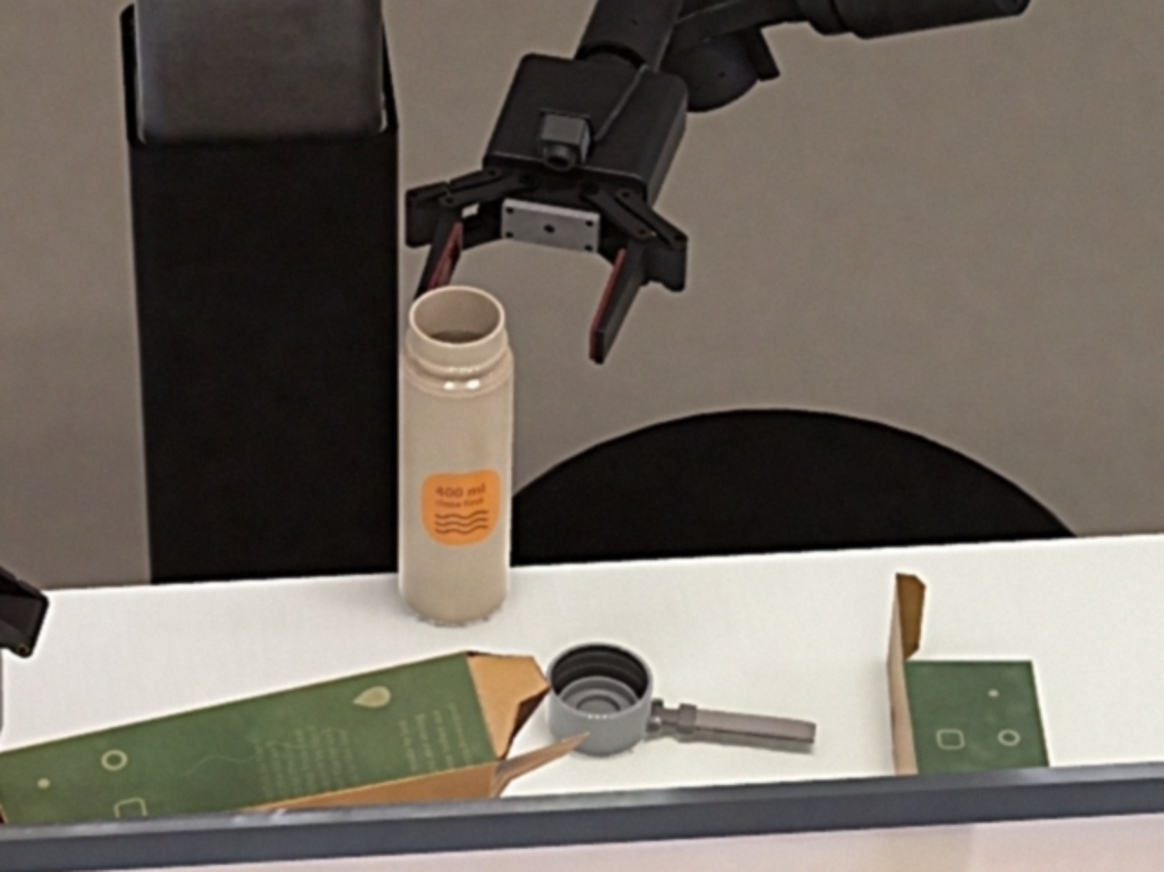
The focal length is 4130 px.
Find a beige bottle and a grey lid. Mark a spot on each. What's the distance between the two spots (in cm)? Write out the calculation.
Beige bottle: at (466, 526), depth ≈ 208.8 cm
Grey lid: at (617, 715), depth ≈ 203.9 cm
Gap across the image ≈ 11.6 cm
Depth gap = 208.8 − 203.9 = 4.9 cm
Straight-line distance = √(gap across the image² + depth gap²) = √(11.6² + 4.9²) = 12.6 cm
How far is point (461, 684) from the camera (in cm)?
174.4
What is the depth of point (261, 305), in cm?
247.0
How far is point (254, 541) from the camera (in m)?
2.589
